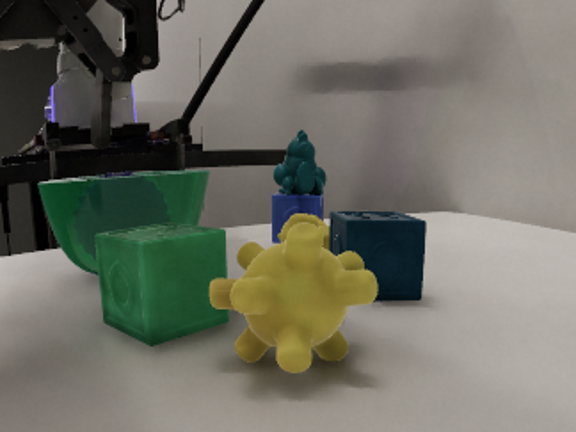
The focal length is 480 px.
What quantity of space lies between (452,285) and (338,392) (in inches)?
8.15

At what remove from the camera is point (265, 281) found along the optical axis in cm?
19.1

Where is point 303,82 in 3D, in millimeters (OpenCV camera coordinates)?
(45, -377, 1338)

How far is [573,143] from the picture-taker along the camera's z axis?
725 mm

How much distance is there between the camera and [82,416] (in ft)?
0.53

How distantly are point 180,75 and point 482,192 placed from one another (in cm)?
153.5

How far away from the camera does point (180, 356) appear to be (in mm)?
222

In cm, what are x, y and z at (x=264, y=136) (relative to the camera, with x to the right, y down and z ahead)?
(-7.4, -25.5, 152.7)

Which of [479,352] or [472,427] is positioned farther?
[479,352]

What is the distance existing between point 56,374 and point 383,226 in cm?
21.1

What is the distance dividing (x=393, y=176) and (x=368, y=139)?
0.12m

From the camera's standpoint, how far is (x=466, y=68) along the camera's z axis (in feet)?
2.94

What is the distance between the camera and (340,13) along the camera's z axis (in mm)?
1183

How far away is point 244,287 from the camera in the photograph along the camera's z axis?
7.18 inches

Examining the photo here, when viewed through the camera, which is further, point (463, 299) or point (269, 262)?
point (463, 299)

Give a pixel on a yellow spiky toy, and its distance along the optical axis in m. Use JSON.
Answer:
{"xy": [290, 287], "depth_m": 0.191}

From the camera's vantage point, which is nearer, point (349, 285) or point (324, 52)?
point (349, 285)

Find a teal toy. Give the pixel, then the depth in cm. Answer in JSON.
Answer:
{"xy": [303, 171], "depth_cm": 52.6}

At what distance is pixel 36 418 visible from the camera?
15.6cm
